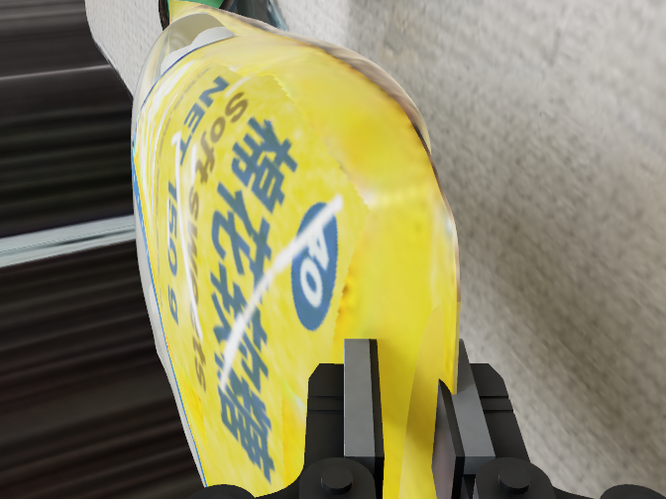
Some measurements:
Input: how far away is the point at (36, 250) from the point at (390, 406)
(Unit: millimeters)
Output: 871
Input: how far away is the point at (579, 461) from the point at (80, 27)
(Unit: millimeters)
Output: 957
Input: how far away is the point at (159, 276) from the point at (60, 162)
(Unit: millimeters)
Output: 839
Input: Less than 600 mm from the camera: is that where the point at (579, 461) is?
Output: Yes.
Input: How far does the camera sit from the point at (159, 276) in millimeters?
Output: 242
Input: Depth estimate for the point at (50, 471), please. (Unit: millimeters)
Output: 711
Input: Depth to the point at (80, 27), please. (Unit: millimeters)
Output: 1081
